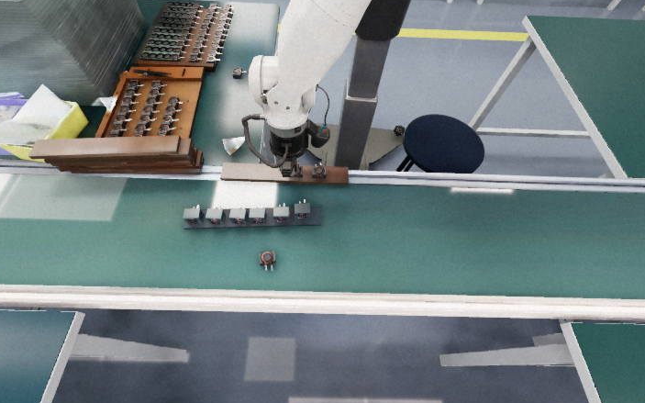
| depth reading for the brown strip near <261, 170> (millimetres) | 708 |
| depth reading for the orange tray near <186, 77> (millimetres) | 837 |
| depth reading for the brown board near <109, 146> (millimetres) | 626 |
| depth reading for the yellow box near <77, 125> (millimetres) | 731 |
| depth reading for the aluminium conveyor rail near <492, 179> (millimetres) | 748 |
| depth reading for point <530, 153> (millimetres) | 1792 |
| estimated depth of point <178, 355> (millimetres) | 1100 |
